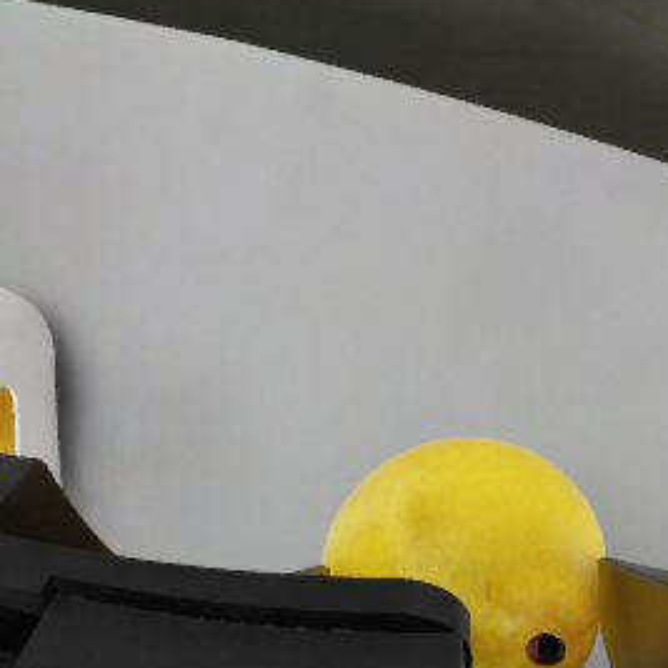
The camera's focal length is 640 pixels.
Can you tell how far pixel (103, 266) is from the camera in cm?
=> ~34.6 cm.
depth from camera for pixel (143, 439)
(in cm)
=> ~33.3 cm.
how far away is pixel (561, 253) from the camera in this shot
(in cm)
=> ~31.8 cm.
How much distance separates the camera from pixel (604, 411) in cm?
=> ~30.7 cm.
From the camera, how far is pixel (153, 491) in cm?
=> ~33.0 cm.
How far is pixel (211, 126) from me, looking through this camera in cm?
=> ~34.8 cm.
